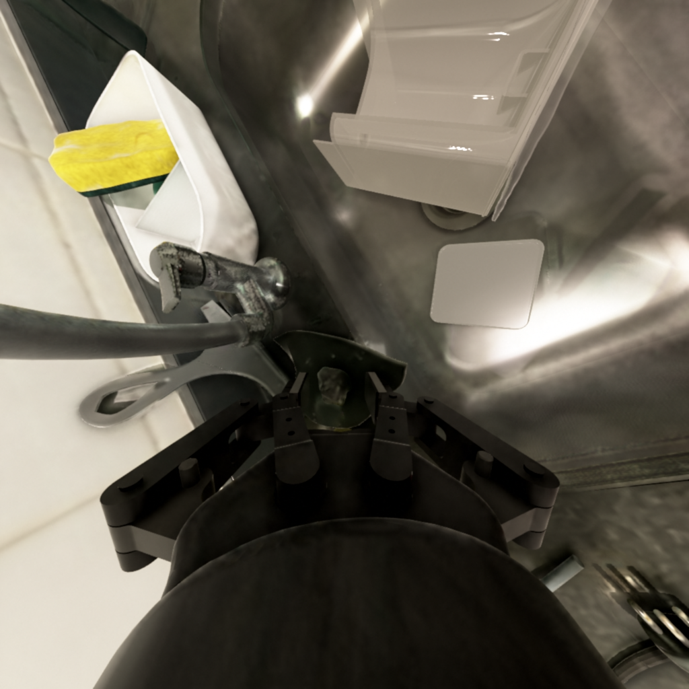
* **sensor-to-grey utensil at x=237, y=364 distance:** 204 mm
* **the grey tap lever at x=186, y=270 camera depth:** 127 mm
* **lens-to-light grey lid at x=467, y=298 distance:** 255 mm
